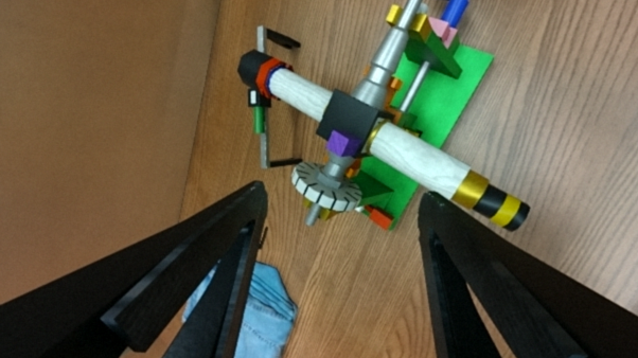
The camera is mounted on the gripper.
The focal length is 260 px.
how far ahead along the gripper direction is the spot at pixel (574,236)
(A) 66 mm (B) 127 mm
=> B
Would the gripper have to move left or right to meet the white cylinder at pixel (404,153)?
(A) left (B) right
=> B
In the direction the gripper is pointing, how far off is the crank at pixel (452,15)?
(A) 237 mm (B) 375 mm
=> A
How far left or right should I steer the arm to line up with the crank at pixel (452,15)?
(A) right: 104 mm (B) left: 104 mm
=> A
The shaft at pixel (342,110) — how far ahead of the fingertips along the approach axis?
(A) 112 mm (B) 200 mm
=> A
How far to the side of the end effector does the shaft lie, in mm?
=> Left: 5 mm
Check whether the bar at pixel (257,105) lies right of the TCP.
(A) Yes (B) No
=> B
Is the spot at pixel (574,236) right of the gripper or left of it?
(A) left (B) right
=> B
